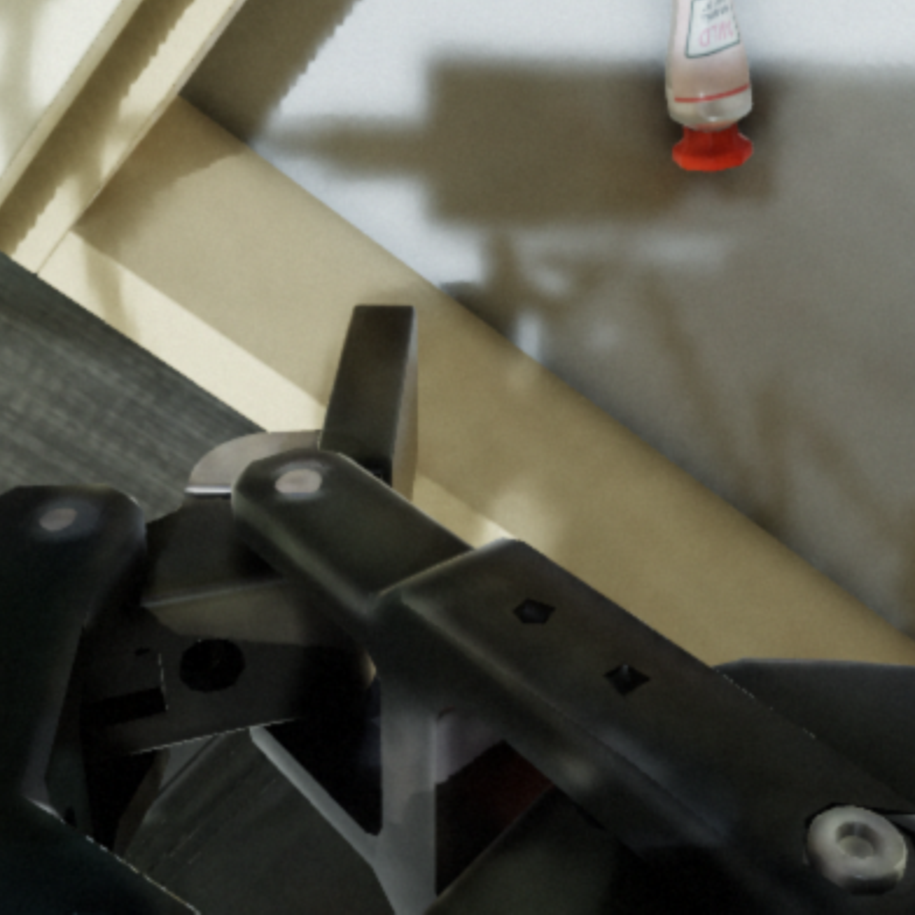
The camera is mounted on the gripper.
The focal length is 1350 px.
the spot at pixel 743,82 from gripper fingertips	14 cm
distance from fingertips to the spot at pixel 299,208	16 cm
